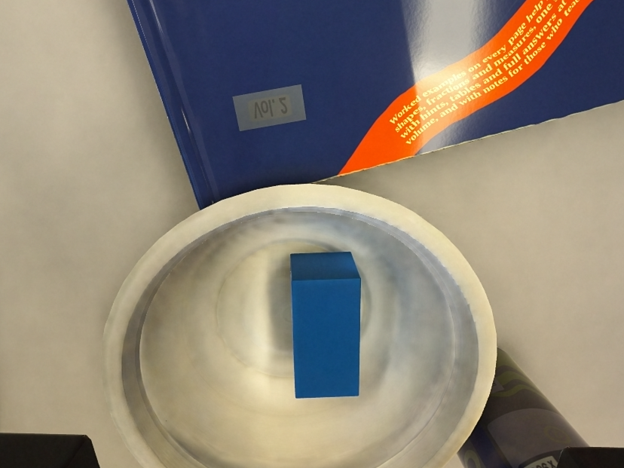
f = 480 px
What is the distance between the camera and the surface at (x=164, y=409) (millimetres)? 214mm
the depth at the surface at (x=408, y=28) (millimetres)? 165mm
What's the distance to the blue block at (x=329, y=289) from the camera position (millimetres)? 204mm
